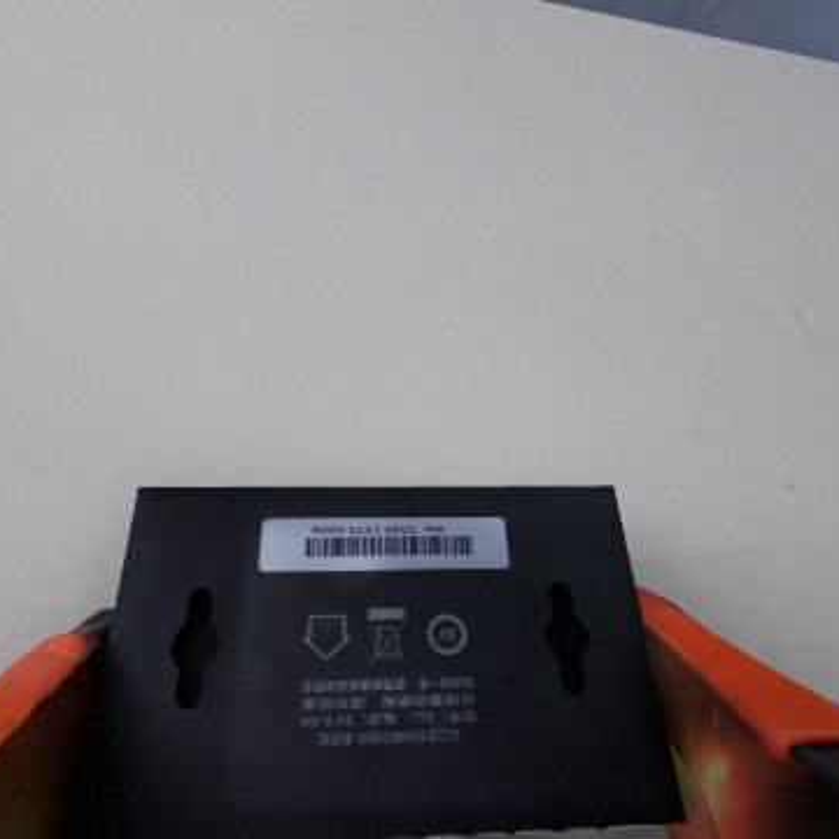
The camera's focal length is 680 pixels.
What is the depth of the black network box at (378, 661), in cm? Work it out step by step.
Real size: about 8.2 cm
Edge pixels: (104, 664), (649, 660)
Size in the image = sqrt((649 - 104)^2 + (664 - 660)^2) = 545 px
Depth = focal length * real size / size in the image = 680 * 8.2 / 545 = 10.2 cm
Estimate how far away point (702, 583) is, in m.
0.18
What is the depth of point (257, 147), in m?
0.22
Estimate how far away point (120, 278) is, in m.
0.18
